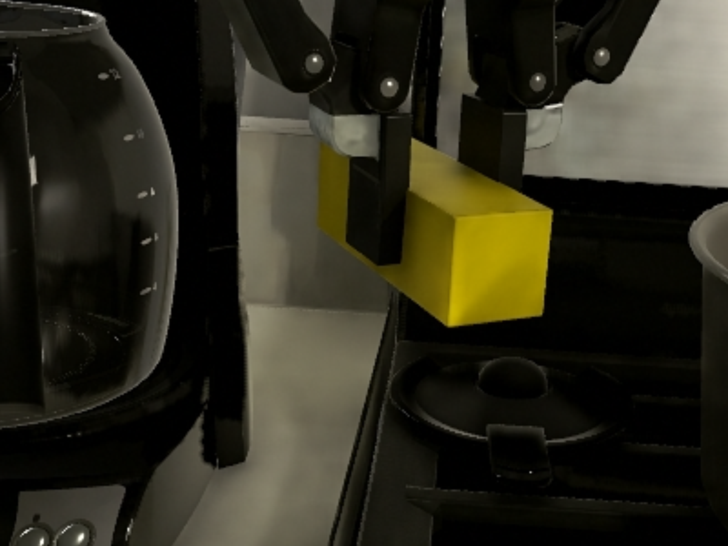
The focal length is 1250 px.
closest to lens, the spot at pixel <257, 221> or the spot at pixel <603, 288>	the spot at pixel <603, 288>
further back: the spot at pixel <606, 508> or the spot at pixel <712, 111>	the spot at pixel <712, 111>
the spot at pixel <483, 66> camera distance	31.7 centimetres
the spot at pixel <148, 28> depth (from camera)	54.9 centimetres
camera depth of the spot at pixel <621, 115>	57.0 centimetres
